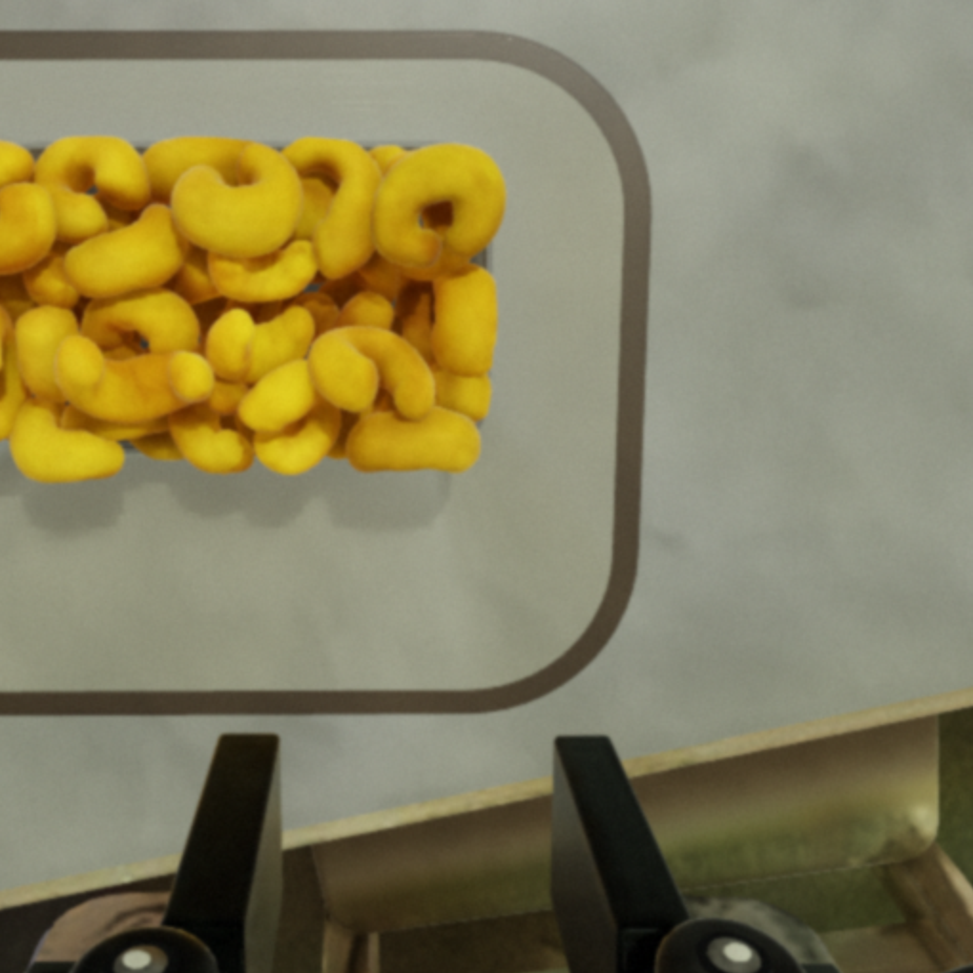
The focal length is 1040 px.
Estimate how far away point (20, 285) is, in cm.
26.6
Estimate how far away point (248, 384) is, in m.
0.281
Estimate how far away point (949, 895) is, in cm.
63.9
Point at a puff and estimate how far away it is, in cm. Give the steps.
Location: (182, 372)
Edge pixels: (55, 373), (209, 395)
Apparent size = sqrt((209 - 55)^2 + (395 - 373)^2) = 156 px
Physical size: about 3.8 cm
Distance = focal length * physical size / apparent size = 1040 * 3.8 / 156 = 25.3 cm
